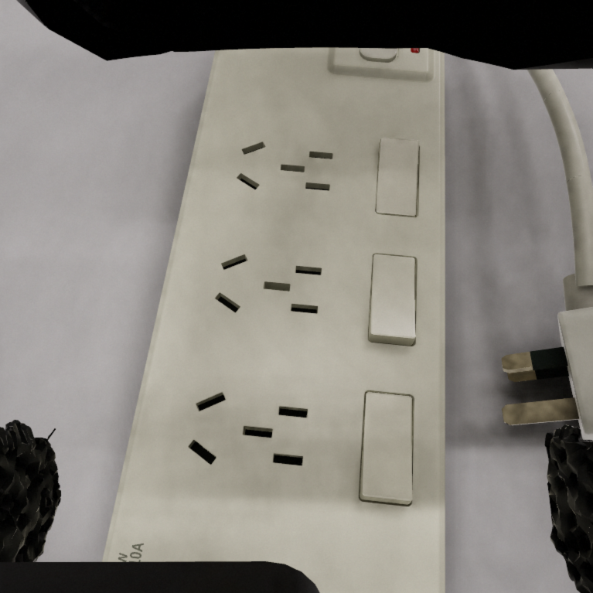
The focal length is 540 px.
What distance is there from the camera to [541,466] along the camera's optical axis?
0.170 m

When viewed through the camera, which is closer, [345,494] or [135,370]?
[345,494]

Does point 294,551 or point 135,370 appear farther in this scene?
point 135,370

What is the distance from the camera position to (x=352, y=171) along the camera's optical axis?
18.0cm

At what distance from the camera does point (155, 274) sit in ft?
0.641

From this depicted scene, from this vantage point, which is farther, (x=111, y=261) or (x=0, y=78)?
(x=0, y=78)

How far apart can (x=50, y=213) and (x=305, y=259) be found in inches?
4.17

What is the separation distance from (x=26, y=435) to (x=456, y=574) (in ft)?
0.421

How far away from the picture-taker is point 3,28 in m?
0.243

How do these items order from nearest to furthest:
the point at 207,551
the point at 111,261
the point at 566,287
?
the point at 207,551
the point at 566,287
the point at 111,261

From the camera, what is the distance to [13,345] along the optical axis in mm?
184

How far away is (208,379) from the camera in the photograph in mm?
152

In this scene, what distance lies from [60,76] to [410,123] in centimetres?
15.2

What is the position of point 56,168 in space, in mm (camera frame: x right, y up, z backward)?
(-95, 51, -213)

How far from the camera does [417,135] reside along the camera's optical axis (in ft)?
0.610

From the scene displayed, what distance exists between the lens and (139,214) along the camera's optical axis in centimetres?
20.5

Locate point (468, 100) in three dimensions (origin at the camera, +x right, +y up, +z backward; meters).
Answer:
(0.073, 0.083, -0.228)

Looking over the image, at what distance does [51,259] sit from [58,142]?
0.175ft

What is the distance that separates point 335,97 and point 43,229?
0.119 m

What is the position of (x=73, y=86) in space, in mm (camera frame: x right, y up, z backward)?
(-96, 90, -230)

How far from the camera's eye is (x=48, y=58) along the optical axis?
23.6cm

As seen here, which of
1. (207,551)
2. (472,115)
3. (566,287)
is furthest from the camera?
(472,115)

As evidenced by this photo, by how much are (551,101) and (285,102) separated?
92mm
